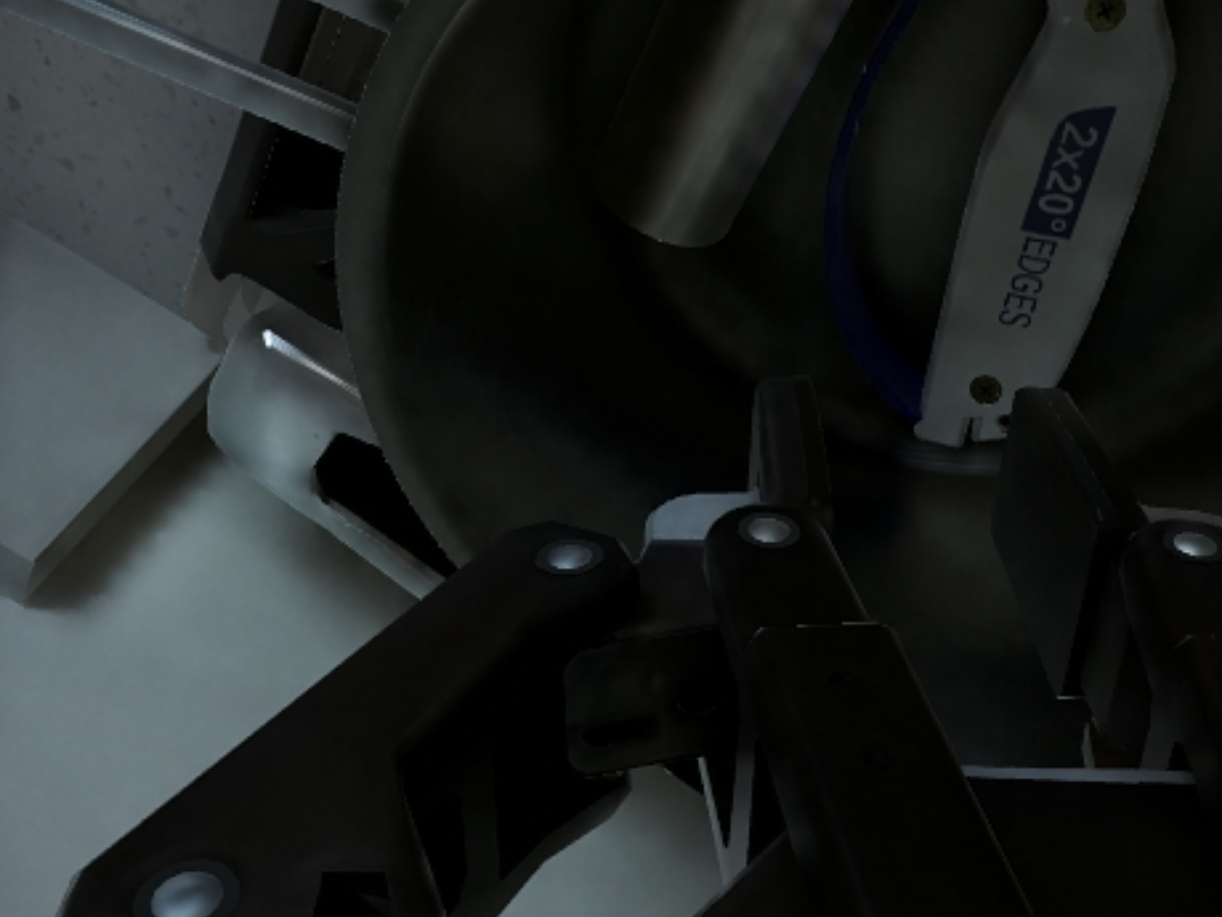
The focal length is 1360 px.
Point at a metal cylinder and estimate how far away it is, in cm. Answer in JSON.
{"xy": [686, 192], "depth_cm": 26.4}
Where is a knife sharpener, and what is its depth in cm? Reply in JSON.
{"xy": [1032, 163], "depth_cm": 26.0}
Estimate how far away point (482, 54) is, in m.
0.217
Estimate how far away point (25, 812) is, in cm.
33.2
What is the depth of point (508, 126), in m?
0.250
